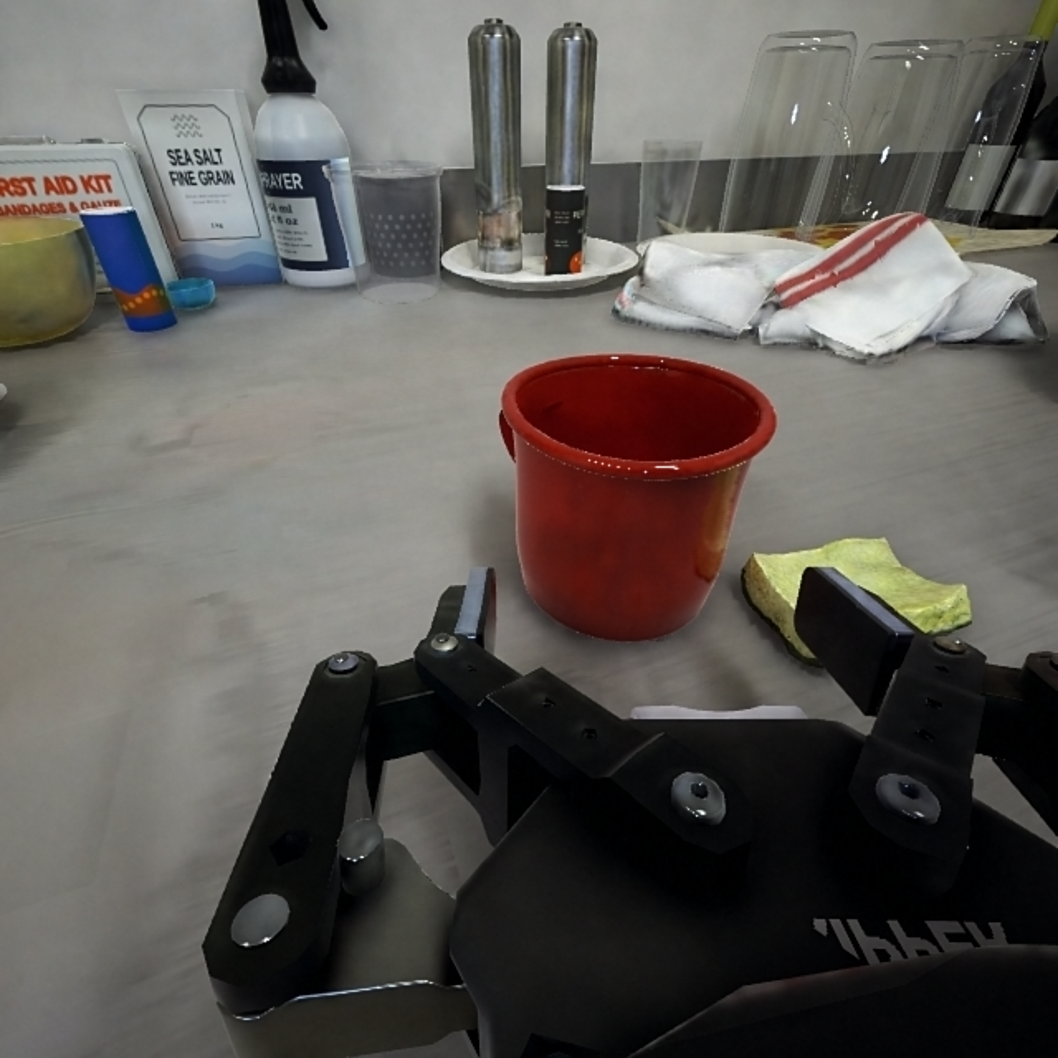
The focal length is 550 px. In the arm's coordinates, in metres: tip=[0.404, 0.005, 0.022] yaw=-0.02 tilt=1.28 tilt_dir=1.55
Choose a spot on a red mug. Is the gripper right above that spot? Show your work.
Red mug: pixel (589, 433)
Going straight down, the gripper lands at: (623, 673)
Offset right in the picture ≈ -0.008 m
Offset up in the picture ≈ 0.088 m
Picture right, in the arm's axes = (cos(yaw), sin(yaw)) = (cos(-0.02), sin(-0.02)) = (1.000, -0.020)
Picture up, in the arm's axes = (-sin(yaw), cos(yaw)) = (0.020, 1.000)
Move = offset right · picture right + offset up · picture up = -0.008 · (1.000, -0.020) + 0.088 · (0.020, 1.000) = (-0.006, 0.088) m
Target = tip + move = (0.404, 0.005) + (-0.006, 0.088) = (0.398, 0.093) m
Length of the move = √((-0.006)² + 0.088²) = 0.088 m
Lined up (within 0.02 m)? 0.088 ≥ 0.02, so no
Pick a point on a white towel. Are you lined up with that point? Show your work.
White towel: pixel (676, 286)
Going straight down, the gripper lands at: (623, 673)
Offset right in the picture ≈ 0.094 m
Offset up in the picture ≈ 0.383 m
Picture right, in the arm's axes = (cos(yaw), sin(yaw)) = (cos(-0.02), sin(-0.02)) = (1.000, -0.020)
Picture up, in the arm's axes = (-sin(yaw), cos(yaw)) = (0.020, 1.000)
Move = offset right · picture right + offset up · picture up = 0.094 · (1.000, -0.020) + 0.383 · (0.020, 1.000) = (0.102, 0.381) m
Target = tip + move = (0.404, 0.005) + (0.102, 0.381) = (0.506, 0.386) m
Length of the move = √(0.102² + 0.381²) = 0.394 m
Lined up (within 0.02 m)? 0.394 ≥ 0.02, so no
